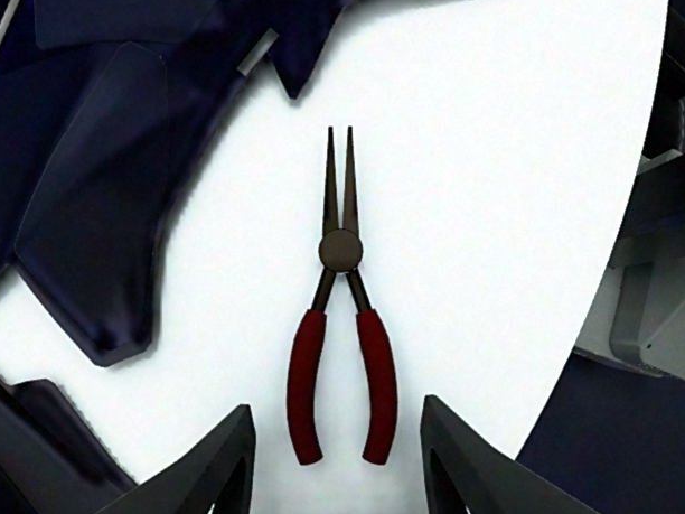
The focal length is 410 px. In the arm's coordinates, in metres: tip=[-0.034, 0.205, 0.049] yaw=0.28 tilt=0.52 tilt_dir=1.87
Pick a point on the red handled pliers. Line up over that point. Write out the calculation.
Red handled pliers: pixel (343, 255)
Going straight down, the gripper lands at: (339, 394)
Error right in the image ≈ 0.002 m
Error up in the image ≈ 0.047 m
Image right, in the arm's axes = (cos(yaw), sin(yaw)) = (cos(0.28), sin(0.28)) = (0.961, 0.276)
Image up, in the arm's axes = (-sin(yaw), cos(yaw)) = (-0.276, 0.961)
Move = error right × image right + error up × image up = 0.002 × (0.961, 0.276) + 0.047 × (-0.276, 0.961) = (-0.011, 0.046) m
New position = tip + move = (-0.034, 0.205) + (-0.011, 0.046) = (-0.045, 0.251) m
Length of the move = √((-0.011)² + 0.046²) = 0.047 m
Lined up to begin with (within 0.02 m)? 0.047 ≥ 0.02, so no
